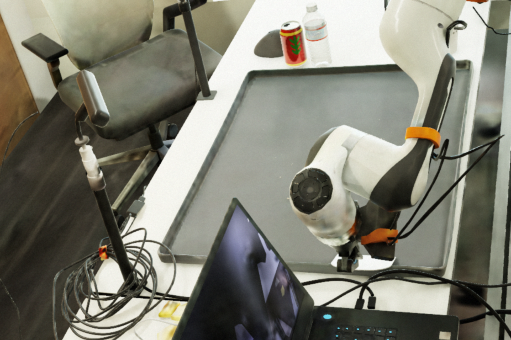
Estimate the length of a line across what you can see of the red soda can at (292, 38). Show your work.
Real size ≈ 13.3 cm
Edges: (289, 21), (297, 66)
Apparent size = √((297 − 289)² + (66 − 21)²) = 46 px
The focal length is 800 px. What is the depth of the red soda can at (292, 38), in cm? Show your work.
Depth = focal length × real size / apparent size = 800 × 13.3 / 46 = 231.3 cm
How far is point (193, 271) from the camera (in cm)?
175.7
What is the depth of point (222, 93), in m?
2.345
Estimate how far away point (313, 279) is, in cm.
164.6
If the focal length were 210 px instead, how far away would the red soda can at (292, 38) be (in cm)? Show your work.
Depth = focal length × real size / apparent size = 210 × 13.3 / 46 = 60.7 cm
